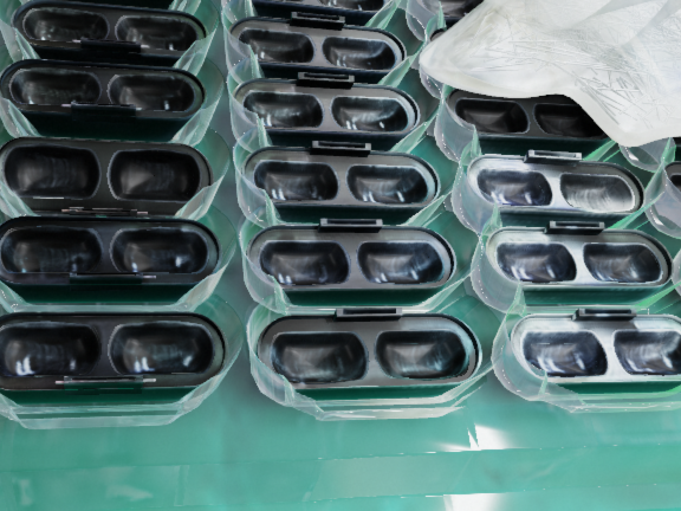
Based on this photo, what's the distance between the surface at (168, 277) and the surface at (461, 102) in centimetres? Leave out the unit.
13
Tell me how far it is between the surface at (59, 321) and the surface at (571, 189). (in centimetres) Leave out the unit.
18
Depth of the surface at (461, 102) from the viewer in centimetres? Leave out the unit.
32
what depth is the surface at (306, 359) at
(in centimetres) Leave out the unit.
25
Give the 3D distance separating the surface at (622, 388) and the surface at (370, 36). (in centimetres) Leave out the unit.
16
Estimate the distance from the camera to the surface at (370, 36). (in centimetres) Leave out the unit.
32
